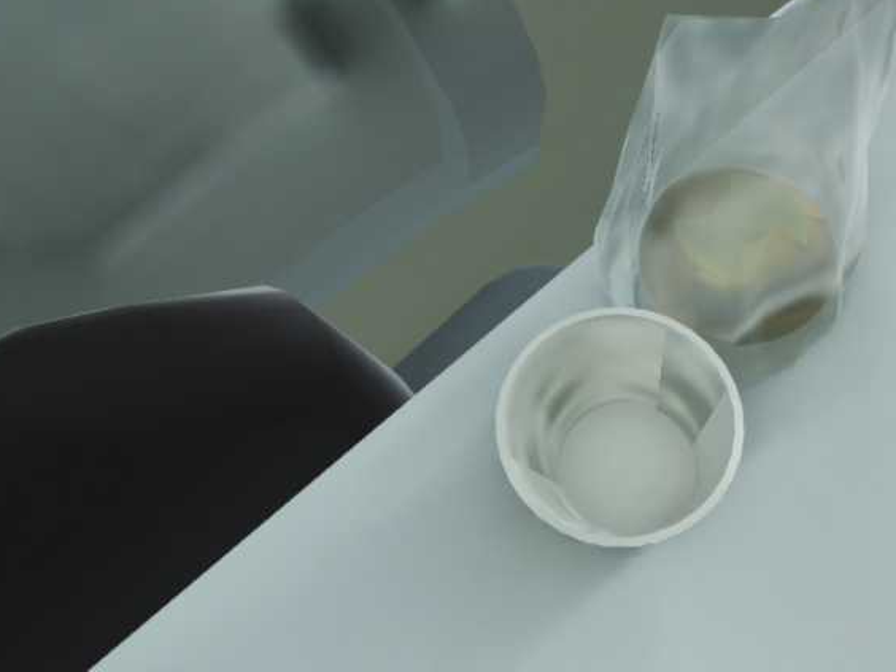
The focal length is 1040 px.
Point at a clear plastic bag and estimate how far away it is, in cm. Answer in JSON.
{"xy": [685, 221], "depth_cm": 26.9}
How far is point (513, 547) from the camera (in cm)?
36.4
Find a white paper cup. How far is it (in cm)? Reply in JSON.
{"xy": [569, 434], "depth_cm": 36.7}
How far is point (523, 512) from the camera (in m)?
0.367
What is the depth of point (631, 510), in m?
0.354
